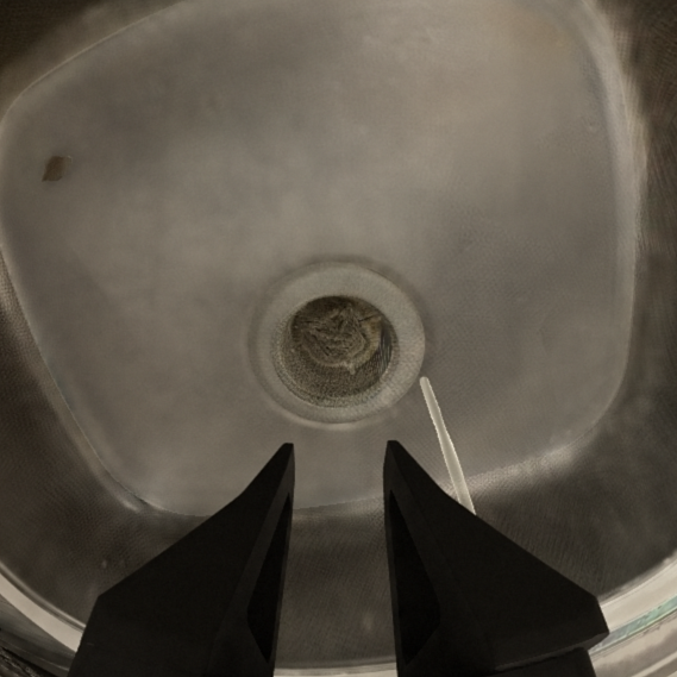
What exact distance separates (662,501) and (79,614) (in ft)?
1.188

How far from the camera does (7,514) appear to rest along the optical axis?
143 millimetres

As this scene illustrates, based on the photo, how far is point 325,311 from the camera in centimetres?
20.2

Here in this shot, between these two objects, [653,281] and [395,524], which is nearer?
[395,524]

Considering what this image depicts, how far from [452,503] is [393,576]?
0.035m

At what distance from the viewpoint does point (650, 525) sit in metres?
0.151

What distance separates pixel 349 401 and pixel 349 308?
5.3cm

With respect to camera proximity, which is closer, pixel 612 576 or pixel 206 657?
pixel 206 657

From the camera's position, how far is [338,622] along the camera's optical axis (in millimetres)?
170

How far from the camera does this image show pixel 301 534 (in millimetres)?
229

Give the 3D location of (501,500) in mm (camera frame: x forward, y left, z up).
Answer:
(217, -107, -107)

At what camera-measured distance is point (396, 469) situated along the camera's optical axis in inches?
3.49

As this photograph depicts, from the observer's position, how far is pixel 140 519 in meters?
0.234

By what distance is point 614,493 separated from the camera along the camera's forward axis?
18.4cm

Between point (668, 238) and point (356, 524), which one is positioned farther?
point (356, 524)

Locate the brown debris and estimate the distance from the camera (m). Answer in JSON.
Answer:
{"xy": [323, 327], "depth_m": 0.201}

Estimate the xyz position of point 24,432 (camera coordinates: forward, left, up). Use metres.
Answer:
(0.174, 0.196, -0.060)

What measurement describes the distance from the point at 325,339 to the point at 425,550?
14.8 centimetres
